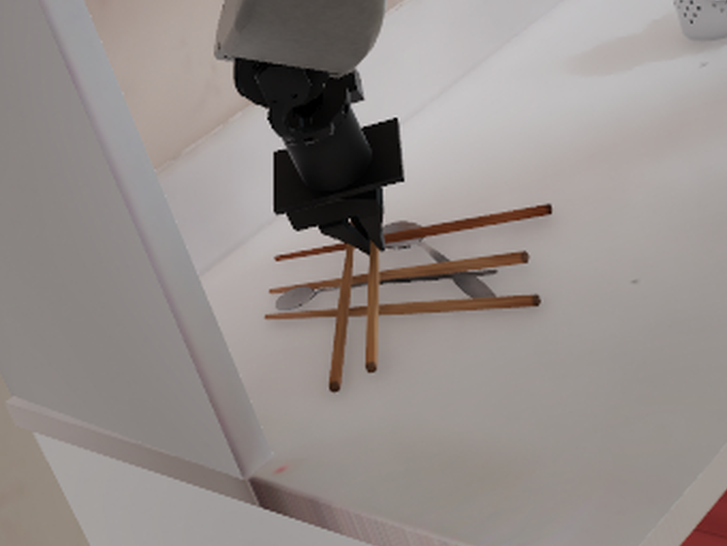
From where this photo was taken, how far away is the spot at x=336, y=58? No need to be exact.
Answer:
100 centimetres
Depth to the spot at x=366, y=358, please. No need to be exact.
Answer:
110 centimetres
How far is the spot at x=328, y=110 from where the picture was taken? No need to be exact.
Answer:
111 centimetres
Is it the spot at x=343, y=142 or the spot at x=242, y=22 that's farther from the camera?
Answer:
The spot at x=343, y=142
